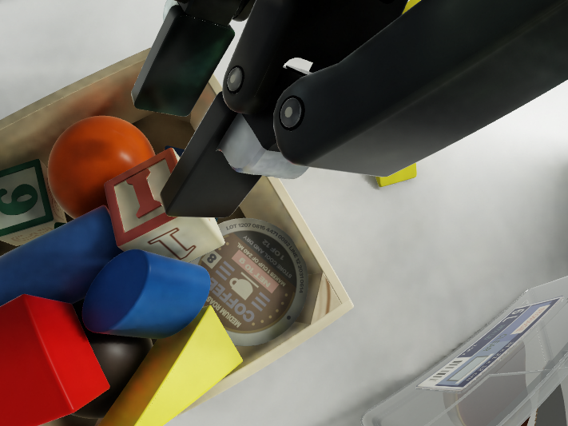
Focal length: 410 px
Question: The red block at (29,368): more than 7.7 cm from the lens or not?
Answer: Yes.

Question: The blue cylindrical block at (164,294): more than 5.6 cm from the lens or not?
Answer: Yes.

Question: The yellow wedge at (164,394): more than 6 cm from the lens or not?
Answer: Yes.

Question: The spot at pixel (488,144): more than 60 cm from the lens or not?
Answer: No.

